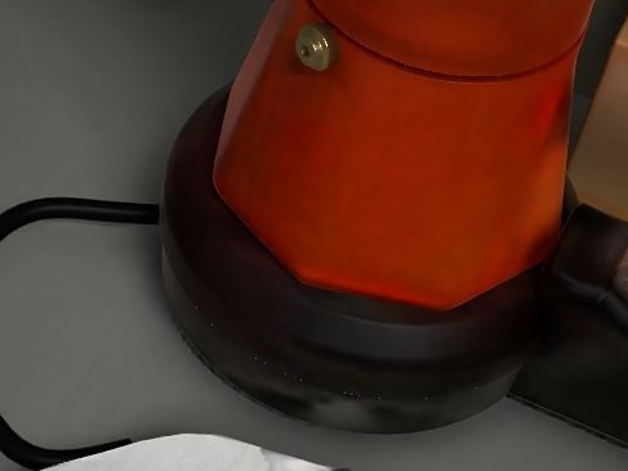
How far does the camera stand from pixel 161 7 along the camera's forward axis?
613mm

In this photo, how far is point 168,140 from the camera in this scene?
1.867ft

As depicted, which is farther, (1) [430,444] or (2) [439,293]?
(1) [430,444]

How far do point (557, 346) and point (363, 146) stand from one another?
0.092 m

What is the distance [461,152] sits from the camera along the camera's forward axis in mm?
440

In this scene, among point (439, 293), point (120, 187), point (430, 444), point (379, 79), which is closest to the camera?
point (379, 79)

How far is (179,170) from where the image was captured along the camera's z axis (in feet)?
1.643

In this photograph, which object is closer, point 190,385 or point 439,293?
point 439,293

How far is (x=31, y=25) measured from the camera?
0.596m

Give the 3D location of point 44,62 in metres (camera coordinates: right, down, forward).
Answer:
(-0.090, -0.058, 0.584)

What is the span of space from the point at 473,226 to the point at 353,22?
66 millimetres

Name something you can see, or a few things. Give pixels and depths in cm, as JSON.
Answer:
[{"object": "red moka pot", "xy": [356, 189], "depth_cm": 44.9}]

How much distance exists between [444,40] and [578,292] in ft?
0.312

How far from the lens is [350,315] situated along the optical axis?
469 mm

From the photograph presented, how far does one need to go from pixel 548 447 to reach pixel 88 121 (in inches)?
7.18

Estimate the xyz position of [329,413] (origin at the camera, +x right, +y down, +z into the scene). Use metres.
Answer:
(0.004, 0.050, 0.489)

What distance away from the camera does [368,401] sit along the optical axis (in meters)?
0.483

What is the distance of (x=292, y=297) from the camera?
1.544ft
